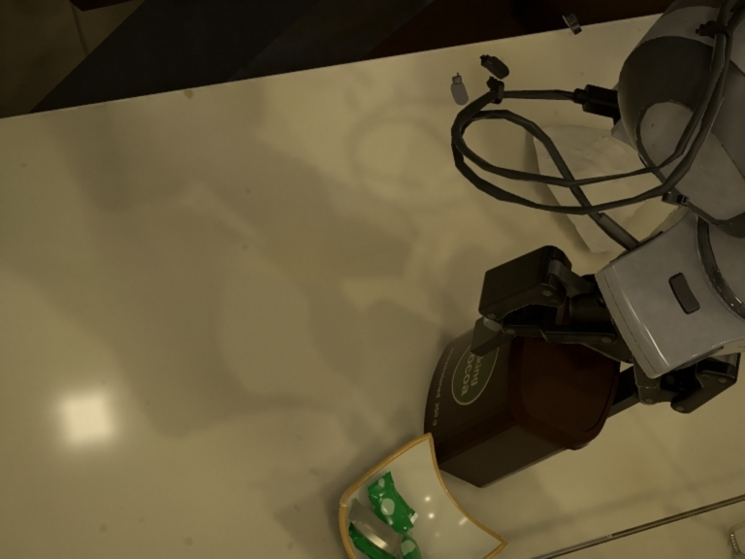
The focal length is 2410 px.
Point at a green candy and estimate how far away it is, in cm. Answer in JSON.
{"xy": [387, 513], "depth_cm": 141.9}
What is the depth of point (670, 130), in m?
1.18
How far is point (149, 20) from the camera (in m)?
2.07
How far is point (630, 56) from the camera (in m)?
1.20
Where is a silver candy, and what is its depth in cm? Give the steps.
Pixel: (373, 527)
Opposite edges: (350, 510), (399, 549)
Apparent span = √((399 - 350)² + (549 - 510)²) = 63 px
Real span ≈ 3.8 cm
Depth = focal length × real span / apparent span = 2410 × 3.8 / 63 = 145.4 cm
